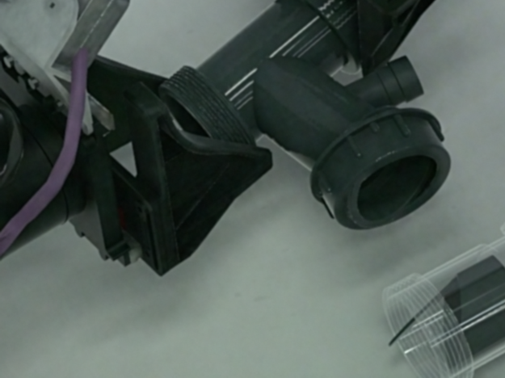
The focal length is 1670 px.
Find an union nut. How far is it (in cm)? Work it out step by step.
Location: (372, 139)
Endpoints: (318, 201), (444, 138)
Span in pixels = √((444 - 318)² + (201 - 138)²) = 141 px
Real span ≈ 6.8 cm
Distance = focal length × real span / span in pixels = 1670 × 6.8 / 141 = 80.5 cm
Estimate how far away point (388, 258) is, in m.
0.862
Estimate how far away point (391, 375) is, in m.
0.828
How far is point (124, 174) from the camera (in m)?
0.760
